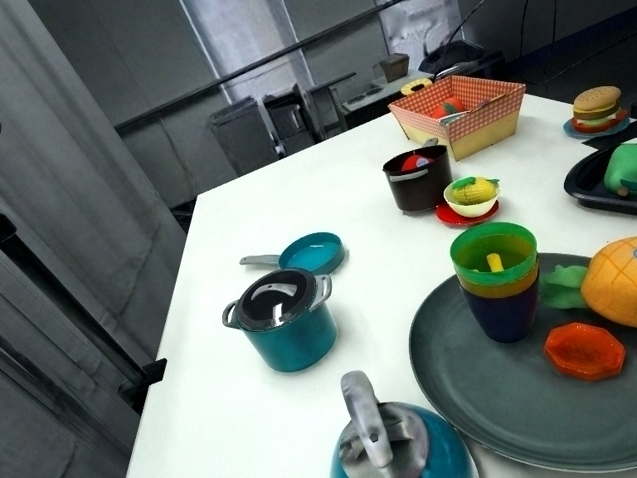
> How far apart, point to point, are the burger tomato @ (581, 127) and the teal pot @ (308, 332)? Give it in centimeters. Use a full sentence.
The vector from the burger tomato @ (581, 127) to the teal pot @ (308, 332) has a length of 62.0 centimetres.
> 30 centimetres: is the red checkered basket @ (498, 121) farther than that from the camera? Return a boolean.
True
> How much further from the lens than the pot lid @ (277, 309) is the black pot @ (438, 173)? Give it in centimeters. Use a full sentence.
From the camera, the black pot @ (438, 173) is more distant than the pot lid @ (277, 309) by 17.5 centimetres.
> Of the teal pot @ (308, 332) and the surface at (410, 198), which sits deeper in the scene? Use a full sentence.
Between the teal pot @ (308, 332) and the surface at (410, 198), the greater distance from the camera belongs to the surface at (410, 198).
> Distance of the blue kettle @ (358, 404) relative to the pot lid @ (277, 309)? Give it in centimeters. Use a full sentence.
Taking depth into account, the pot lid @ (277, 309) and the blue kettle @ (358, 404) are 20.8 centimetres apart.
